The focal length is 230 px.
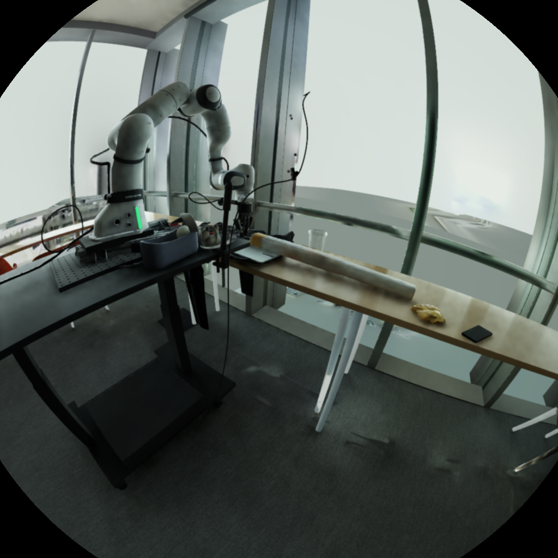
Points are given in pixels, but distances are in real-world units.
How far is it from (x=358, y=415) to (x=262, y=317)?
3.408 feet

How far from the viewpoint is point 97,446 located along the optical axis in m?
0.576

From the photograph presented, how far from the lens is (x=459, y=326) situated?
626mm

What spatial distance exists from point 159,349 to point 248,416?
67.0 cm

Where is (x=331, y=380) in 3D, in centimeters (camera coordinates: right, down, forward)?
(31.7, 61.2, 126.4)

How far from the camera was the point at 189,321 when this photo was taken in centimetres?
166.4

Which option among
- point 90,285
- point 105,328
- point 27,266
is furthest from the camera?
point 105,328

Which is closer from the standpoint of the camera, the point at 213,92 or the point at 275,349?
the point at 213,92

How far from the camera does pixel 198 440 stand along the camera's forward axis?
0.843 m

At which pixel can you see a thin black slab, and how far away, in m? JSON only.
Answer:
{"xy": [478, 334], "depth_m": 0.568}

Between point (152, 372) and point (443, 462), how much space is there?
1.563m

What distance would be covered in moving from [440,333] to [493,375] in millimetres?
1148

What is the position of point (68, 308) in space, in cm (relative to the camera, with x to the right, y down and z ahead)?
(-45.4, 6.3, 34.5)

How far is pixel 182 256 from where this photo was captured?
0.607m

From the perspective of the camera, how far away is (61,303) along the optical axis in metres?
0.354

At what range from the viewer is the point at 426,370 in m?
1.293

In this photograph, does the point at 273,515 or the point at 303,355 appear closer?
the point at 273,515

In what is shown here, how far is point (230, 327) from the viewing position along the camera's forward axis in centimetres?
166.8
